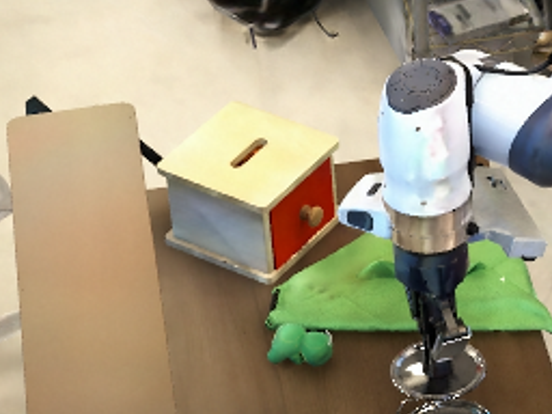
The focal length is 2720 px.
Question: Compute the depth of the wooden box at (277,218) in camera coordinates. Answer in a sentence.
Answer: The wooden box at (277,218) lies at roughly 2.99 m from the camera.

Question: Estimate the distance between the camera and the pot lid at (421,382). Answer in a sentence.
Answer: The z-distance from the camera to the pot lid at (421,382) is 2.78 m.

Question: What is the distance between the wooden box at (277,218) and the pot lid at (421,382), measured point to point? Answer in a sentence.
Answer: The wooden box at (277,218) and the pot lid at (421,382) sit about 0.30 m from each other.

Question: Who's farther from the camera here, the spot at pixel (341,318) or the spot at pixel (44,85)? Answer in a sentence.
Answer: Looking at the spot at pixel (341,318) and the spot at pixel (44,85), the one further back is the spot at pixel (44,85).

Question: Range to the spot at pixel (462,65)? Answer in a sentence.
Answer: The depth of the spot at pixel (462,65) is 2.62 m.

Question: What's the depth of the spot at pixel (167,292) in this frame? Answer in a sentence.
Answer: The range from the camera to the spot at pixel (167,292) is 3.02 m.

